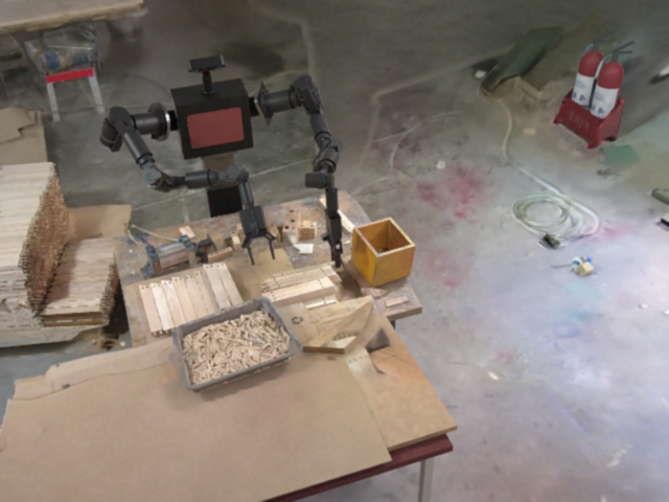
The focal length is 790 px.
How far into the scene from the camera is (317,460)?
2434 mm

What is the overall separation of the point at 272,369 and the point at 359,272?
2.216 feet

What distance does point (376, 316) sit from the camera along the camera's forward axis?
2931 millimetres

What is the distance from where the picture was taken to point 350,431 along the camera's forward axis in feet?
8.263

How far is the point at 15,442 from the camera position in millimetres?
2501

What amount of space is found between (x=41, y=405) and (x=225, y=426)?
63.8 cm

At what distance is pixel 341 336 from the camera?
9.211ft

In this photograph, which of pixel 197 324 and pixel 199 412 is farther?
pixel 197 324

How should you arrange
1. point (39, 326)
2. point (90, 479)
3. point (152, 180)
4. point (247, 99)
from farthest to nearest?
point (39, 326)
point (247, 99)
point (152, 180)
point (90, 479)

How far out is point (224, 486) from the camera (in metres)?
2.368

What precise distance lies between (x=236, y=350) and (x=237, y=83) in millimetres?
1289

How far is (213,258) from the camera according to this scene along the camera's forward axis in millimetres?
3306

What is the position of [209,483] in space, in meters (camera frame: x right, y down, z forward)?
(-0.377, 0.701, 2.377)

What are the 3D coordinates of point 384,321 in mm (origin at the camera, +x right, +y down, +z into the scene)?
(183, 260, 2909)

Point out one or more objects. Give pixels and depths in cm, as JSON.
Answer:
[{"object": "yellow wooden box", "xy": [399, 266], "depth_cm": 314.7}, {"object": "wooden slat", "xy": [204, 282], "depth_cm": 318.1}]

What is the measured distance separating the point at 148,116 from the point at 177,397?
4.235 feet

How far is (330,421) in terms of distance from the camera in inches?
100.37

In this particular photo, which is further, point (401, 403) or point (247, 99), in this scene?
point (247, 99)
